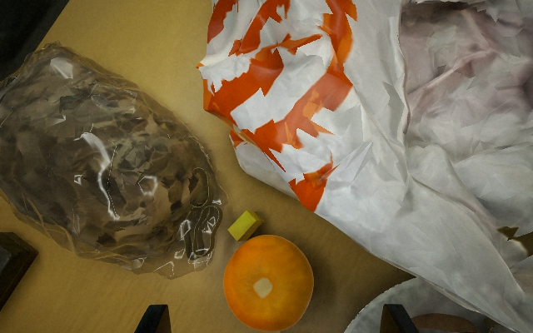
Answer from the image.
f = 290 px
Robot, is the orange toy under 0.05 m from your finger tips? Yes or no?
No.

How far must I push the gripper forward so the fingertips line up with the yellow block? I need it in meters.
0.13 m.

How far should the end effector advance along its axis to be level with the surface at (x=77, y=39)? I need it in meters.
0.31 m.

